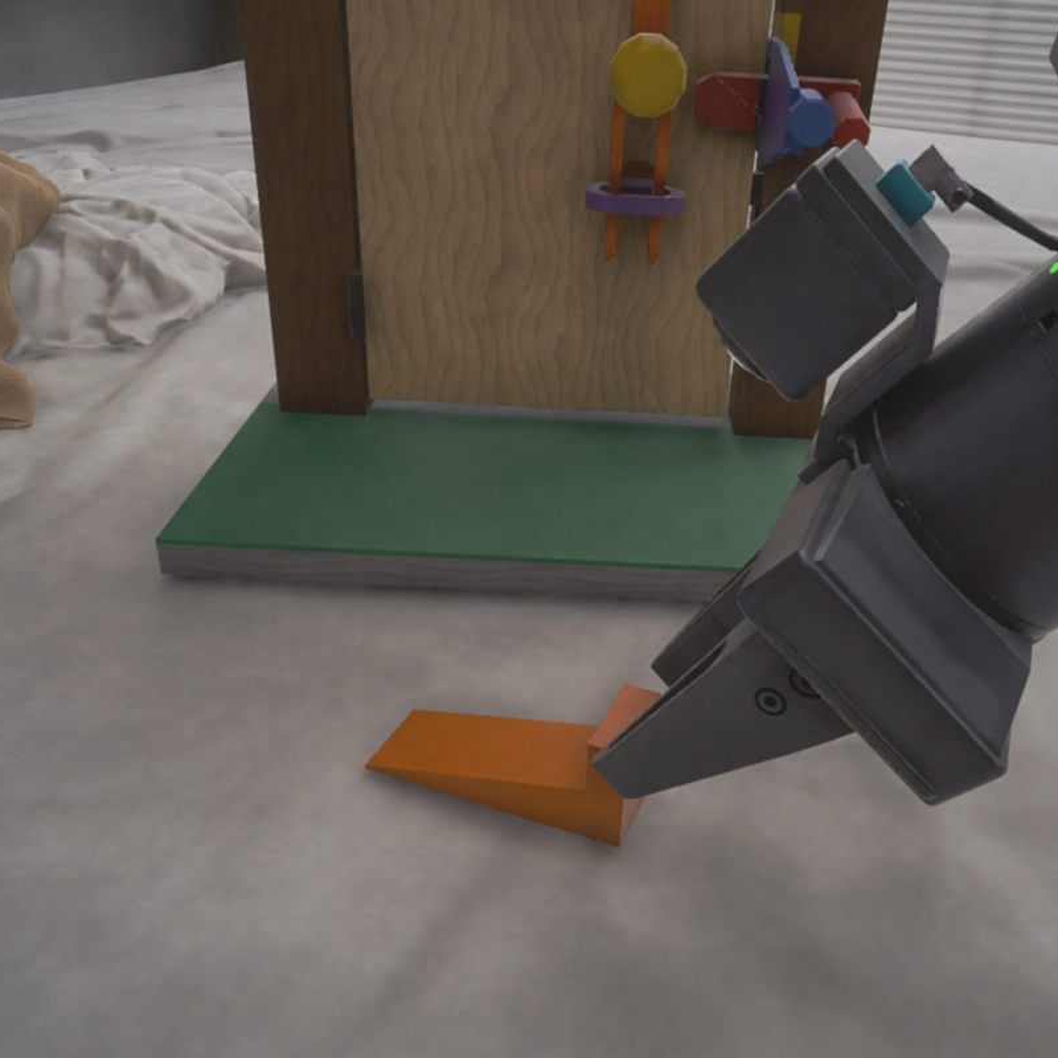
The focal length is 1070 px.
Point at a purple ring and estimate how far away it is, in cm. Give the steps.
Pixel: (640, 191)
Opposite edges: (585, 193), (683, 199)
Apparent size = √((683 − 585)² + (199 − 193)²) = 98 px
Actual size ≈ 3.5 cm
Depth = focal length × actual size ÷ apparent size = 1070 × 3.5 ÷ 98 = 38.2 cm
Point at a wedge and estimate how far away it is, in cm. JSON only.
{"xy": [513, 759], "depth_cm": 27.3}
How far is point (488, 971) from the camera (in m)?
0.229
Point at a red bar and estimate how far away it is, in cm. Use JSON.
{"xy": [742, 109], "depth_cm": 38.4}
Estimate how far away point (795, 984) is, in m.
0.230
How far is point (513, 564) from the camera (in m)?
0.357
